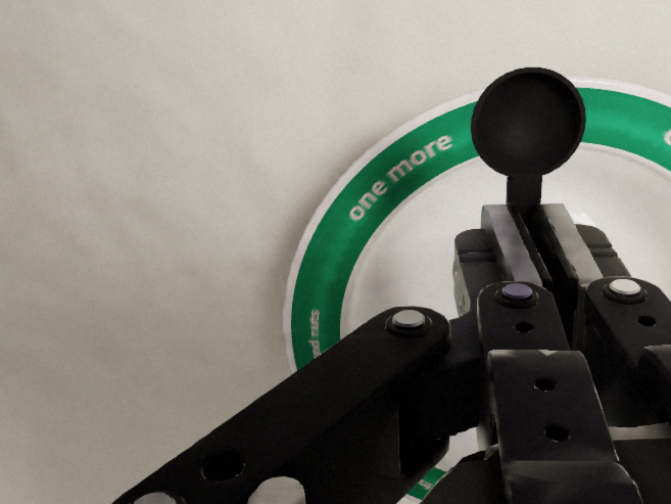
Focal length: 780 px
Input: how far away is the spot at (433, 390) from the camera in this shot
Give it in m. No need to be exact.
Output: 0.12
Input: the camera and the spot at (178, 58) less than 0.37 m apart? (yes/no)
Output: Yes
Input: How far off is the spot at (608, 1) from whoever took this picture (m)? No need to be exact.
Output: 0.25
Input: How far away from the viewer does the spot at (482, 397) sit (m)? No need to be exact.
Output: 0.11
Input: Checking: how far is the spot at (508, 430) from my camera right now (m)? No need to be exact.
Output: 0.09
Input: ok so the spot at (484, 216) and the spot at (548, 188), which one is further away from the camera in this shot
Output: spot at (548, 188)
